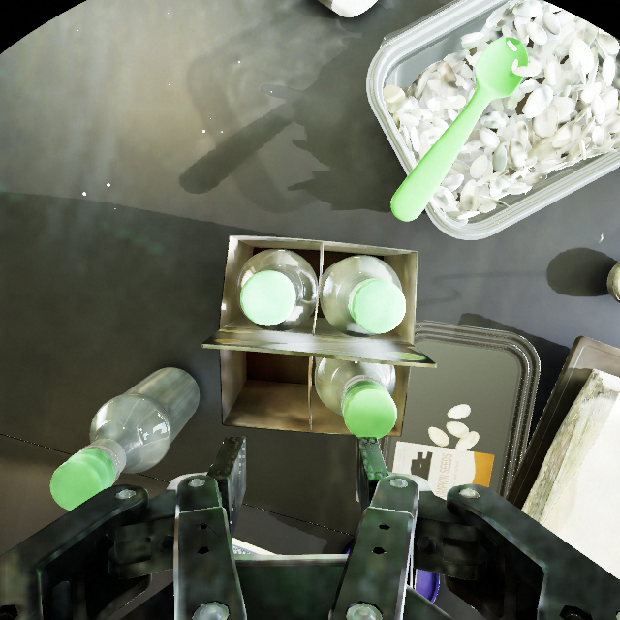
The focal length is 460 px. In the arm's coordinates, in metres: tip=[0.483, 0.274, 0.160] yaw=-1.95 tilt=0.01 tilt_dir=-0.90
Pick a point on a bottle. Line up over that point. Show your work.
Bottle: pixel (135, 425)
Going straight down, the gripper lands at: (304, 356)
Offset right in the picture: about -0.100 m
Offset up in the picture: about -0.019 m
Picture right, in the arm's axes = (cos(yaw), sin(yaw)) = (cos(-1.95), sin(-1.95)) = (-0.370, -0.929)
Picture up, in the arm's axes = (-sin(yaw), cos(yaw)) = (0.929, -0.370)
Move = offset right * picture right + offset up * picture up = -0.100 * (-0.370, -0.929) + (-0.019) * (0.929, -0.370) = (0.019, 0.100) m
Goal = tip + move = (0.483, 0.274) + (0.019, 0.100) = (0.502, 0.374) m
Distance to move = sqrt(0.019^2 + 0.100^2) = 0.102 m
Lined up to begin with (within 0.02 m)? 0.102 >= 0.02, so no
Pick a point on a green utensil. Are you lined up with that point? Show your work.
Green utensil: pixel (493, 60)
Going straight down, the gripper lands at: (304, 356)
Offset right in the picture: about 0.134 m
Offset up in the picture: about 0.217 m
Picture right, in the arm's axes = (cos(yaw), sin(yaw)) = (cos(-1.95), sin(-1.95)) = (-0.370, -0.929)
Picture up, in the arm's axes = (-sin(yaw), cos(yaw)) = (0.929, -0.370)
Move = offset right * picture right + offset up * picture up = 0.134 * (-0.370, -0.929) + 0.217 * (0.929, -0.370) = (0.152, -0.205) m
Goal = tip + move = (0.483, 0.274) + (0.152, -0.205) = (0.635, 0.069) m
Distance to move = sqrt(0.152^2 + (-0.205)^2) = 0.255 m
Lined up (within 0.02 m)? 0.255 >= 0.02, so no
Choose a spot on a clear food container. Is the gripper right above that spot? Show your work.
Clear food container: pixel (411, 34)
Going straight down, the gripper lands at: (304, 356)
Offset right in the picture: about 0.070 m
Offset up in the picture: about 0.222 m
Picture right, in the arm's axes = (cos(yaw), sin(yaw)) = (cos(-1.95), sin(-1.95)) = (-0.370, -0.929)
Picture up, in the arm's axes = (-sin(yaw), cos(yaw)) = (0.929, -0.370)
Move = offset right * picture right + offset up * picture up = 0.070 * (-0.370, -0.929) + 0.222 * (0.929, -0.370) = (0.180, -0.147) m
Goal = tip + move = (0.483, 0.274) + (0.180, -0.147) = (0.663, 0.127) m
Distance to move = sqrt(0.180^2 + (-0.147)^2) = 0.232 m
Lined up (within 0.02 m)? 0.232 >= 0.02, so no
